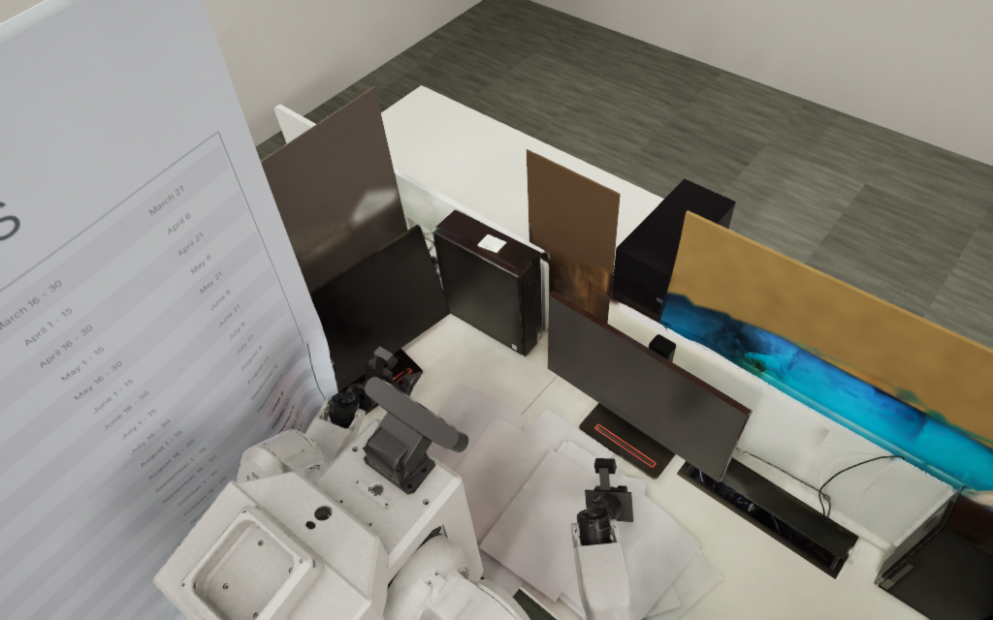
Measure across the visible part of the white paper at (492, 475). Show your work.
Actual size ≈ 16.3 cm
Opposite edges: (467, 454), (516, 495)
Apparent size = √((516 − 467)² + (495 − 454)²) = 64 px
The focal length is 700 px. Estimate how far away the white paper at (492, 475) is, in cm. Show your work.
Distance = focal length × actual size ÷ apparent size = 700 × 16.3 ÷ 64 = 178.3 cm
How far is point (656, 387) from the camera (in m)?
1.492
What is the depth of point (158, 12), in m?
0.807
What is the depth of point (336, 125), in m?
1.709
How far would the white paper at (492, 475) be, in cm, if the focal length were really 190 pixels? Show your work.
Distance = focal length × actual size ÷ apparent size = 190 × 16.3 ÷ 64 = 48.4 cm
